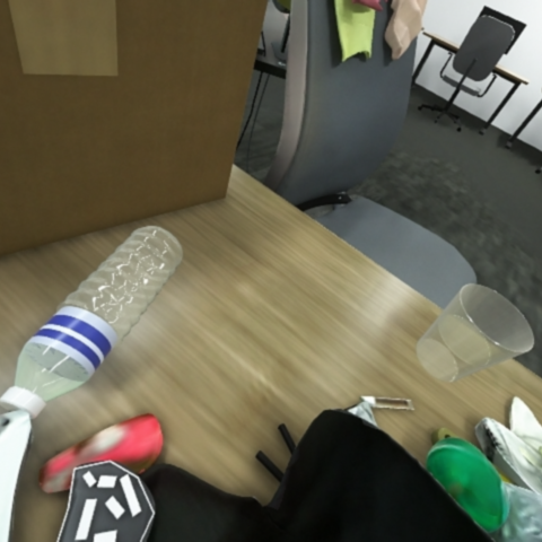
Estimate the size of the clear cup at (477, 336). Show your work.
Real size ≈ 12.5 cm
Edges: (436, 378), (511, 303)
Size in the image = sqrt((511 - 436)^2 + (378 - 303)^2) = 106 px
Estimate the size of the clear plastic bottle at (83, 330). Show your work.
Real size ≈ 17.5 cm
Edges: (28, 390), (172, 235)
Size in the image = sqrt((172 - 28)^2 + (390 - 235)^2) = 212 px
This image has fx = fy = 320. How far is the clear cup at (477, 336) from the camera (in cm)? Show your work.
Distance = focal length * real size / size in the image = 320 * 12.5 / 106 = 37.7 cm
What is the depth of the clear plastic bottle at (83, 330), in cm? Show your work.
Distance = focal length * real size / size in the image = 320 * 17.5 / 212 = 26.4 cm
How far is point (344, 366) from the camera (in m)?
0.370
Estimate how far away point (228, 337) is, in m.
0.347
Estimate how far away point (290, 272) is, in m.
0.443
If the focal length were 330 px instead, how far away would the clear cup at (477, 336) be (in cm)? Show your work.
Distance = focal length * real size / size in the image = 330 * 12.5 / 106 = 38.9 cm
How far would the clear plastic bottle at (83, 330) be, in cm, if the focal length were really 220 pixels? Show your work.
Distance = focal length * real size / size in the image = 220 * 17.5 / 212 = 18.2 cm
